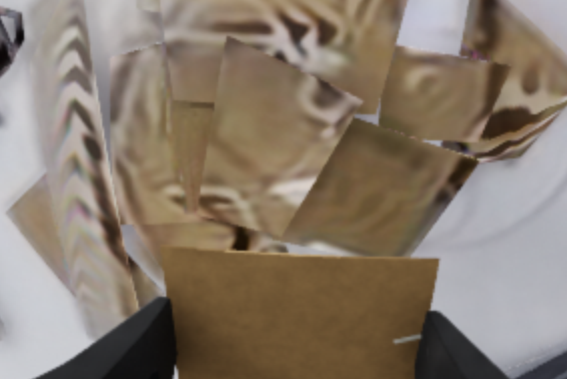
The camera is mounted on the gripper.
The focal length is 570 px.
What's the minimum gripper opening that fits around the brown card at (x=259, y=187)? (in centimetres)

About 3.8 centimetres

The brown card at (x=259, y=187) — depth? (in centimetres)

About 18.2 centimetres

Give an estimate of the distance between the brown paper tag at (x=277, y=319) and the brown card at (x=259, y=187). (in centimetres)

About 8.0 centimetres

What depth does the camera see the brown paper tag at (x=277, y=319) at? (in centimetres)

About 10.4 centimetres

